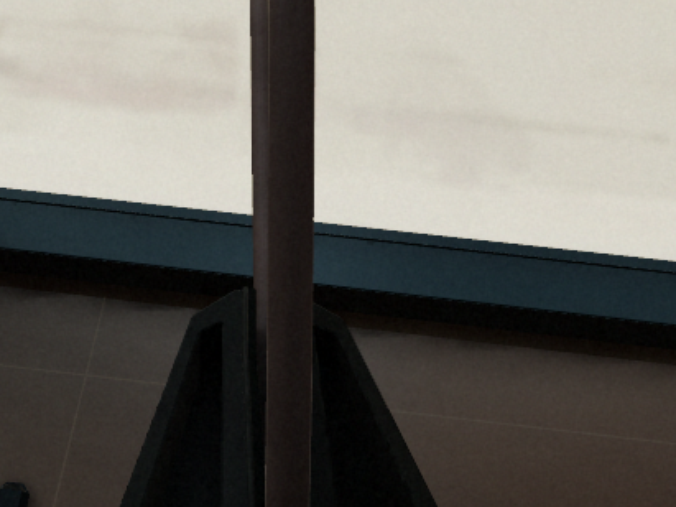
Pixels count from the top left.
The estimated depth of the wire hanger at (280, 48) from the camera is 7.2 centimeters.
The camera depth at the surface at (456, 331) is 124.1 centimeters.
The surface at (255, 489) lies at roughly 8.9 centimeters from the camera.
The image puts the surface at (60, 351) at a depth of 116.8 centimeters.
